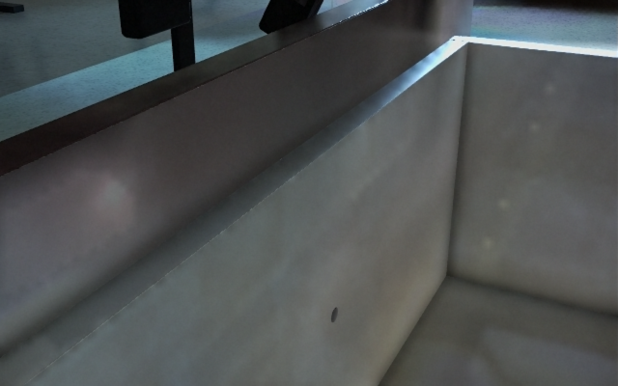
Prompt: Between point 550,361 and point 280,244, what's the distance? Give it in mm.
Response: 274

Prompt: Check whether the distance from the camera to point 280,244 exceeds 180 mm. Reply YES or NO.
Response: YES.

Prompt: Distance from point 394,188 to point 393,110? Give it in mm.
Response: 50

